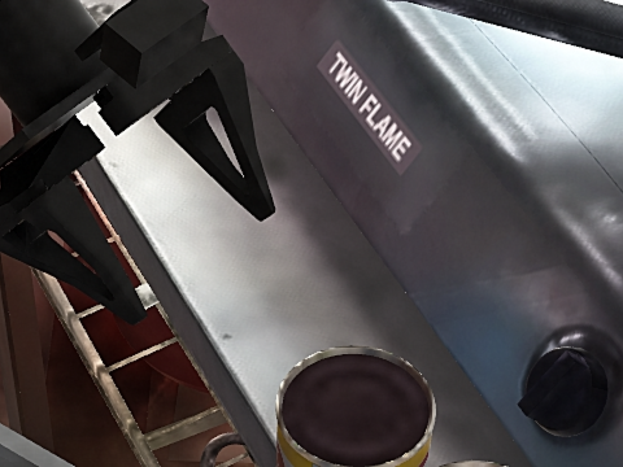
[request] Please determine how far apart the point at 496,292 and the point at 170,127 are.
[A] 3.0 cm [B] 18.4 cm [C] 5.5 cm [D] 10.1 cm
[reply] [B] 18.4 cm
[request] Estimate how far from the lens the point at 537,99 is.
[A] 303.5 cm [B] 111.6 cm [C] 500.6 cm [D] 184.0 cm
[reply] [B] 111.6 cm
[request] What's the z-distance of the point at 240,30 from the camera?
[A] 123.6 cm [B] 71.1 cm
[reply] [A] 123.6 cm
